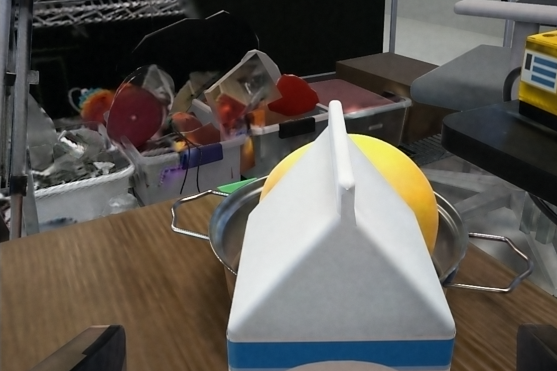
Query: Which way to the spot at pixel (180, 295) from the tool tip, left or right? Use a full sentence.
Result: The side of the gripper that the spot at pixel (180, 295) is on is the left.
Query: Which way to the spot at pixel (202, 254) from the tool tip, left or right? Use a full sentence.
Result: The side of the gripper that the spot at pixel (202, 254) is on is the left.
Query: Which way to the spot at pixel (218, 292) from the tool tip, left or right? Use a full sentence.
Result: The side of the gripper that the spot at pixel (218, 292) is on is the left.
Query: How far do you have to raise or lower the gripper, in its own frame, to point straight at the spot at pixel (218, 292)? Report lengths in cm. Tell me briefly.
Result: Go 1.5 cm down.
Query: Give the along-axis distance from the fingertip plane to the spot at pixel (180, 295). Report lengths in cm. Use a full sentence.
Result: Moving straight along its axis, the tool tip reaches the level of the spot at pixel (180, 295) after 11.9 cm.
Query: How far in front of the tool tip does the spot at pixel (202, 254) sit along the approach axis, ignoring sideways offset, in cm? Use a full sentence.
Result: Along where the gripper points, the separation between its tips and the spot at pixel (202, 254) is 14.5 cm.
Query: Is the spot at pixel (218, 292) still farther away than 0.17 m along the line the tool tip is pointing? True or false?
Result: False.
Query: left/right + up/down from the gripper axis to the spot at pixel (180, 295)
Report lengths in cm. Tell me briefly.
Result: It's 5.6 cm left and 1.6 cm down.
